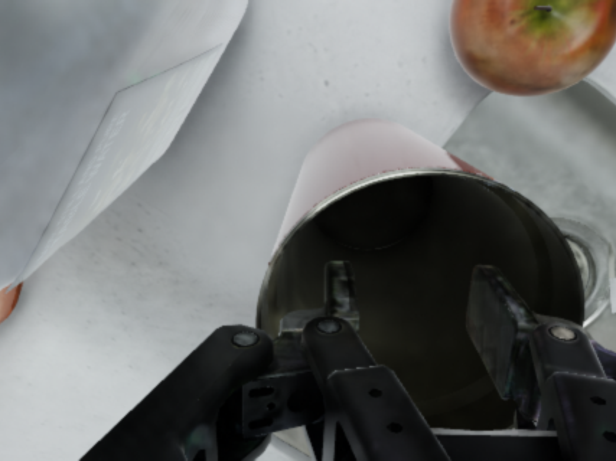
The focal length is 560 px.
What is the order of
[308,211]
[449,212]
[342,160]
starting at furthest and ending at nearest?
[449,212] > [342,160] > [308,211]

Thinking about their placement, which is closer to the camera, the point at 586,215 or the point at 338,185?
the point at 338,185

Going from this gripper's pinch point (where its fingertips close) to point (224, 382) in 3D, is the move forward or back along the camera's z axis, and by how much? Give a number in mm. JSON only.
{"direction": "back", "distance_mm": 66}

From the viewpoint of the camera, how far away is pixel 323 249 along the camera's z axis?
0.868 feet

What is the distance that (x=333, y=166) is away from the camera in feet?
0.574

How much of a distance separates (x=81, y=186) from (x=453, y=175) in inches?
3.47

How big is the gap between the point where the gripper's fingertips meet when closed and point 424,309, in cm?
5.9

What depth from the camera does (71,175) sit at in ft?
0.393

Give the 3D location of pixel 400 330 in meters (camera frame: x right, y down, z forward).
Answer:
(0.036, 0.039, 0.219)

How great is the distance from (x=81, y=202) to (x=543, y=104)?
362mm

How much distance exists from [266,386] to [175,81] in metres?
0.096

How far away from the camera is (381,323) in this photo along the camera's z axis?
8.84 inches

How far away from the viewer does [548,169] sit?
43.5cm

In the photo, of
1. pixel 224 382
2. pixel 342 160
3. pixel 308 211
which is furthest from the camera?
pixel 342 160

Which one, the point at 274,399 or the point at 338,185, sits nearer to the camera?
the point at 274,399

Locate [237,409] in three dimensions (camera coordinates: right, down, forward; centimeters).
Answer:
(-1.5, 3.8, 11.7)

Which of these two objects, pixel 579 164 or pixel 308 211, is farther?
pixel 579 164

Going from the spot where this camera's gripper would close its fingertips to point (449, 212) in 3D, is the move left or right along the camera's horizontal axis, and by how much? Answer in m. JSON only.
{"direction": "right", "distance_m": 0.032}

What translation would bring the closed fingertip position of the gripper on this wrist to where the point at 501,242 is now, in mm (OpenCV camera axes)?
(36, -14, 22)

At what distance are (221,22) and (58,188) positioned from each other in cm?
9.9

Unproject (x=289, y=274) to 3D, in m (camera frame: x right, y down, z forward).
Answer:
(-0.007, 0.016, 0.199)

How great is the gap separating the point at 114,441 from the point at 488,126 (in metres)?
0.391

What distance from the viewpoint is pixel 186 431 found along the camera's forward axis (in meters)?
0.092

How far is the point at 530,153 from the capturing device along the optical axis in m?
0.430

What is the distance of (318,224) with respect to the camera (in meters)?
0.280

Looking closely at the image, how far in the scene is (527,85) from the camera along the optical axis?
0.717 feet

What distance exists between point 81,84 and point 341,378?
0.226 feet
